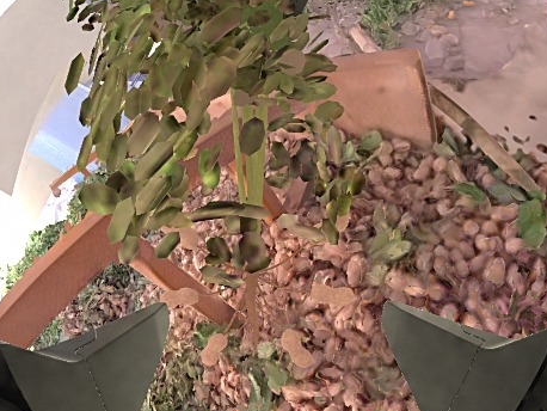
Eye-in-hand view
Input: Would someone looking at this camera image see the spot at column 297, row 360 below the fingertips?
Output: yes
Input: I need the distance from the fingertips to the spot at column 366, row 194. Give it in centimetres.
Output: 24.6
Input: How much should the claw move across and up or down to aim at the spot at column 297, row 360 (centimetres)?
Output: 2.4 to the right; 7.7 down
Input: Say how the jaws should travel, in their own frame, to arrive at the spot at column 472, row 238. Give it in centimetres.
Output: 19.7 to the right; 0.8 up; 10.4 forward
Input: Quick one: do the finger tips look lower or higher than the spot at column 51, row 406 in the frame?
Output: higher
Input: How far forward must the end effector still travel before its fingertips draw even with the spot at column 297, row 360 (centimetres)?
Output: 6.8
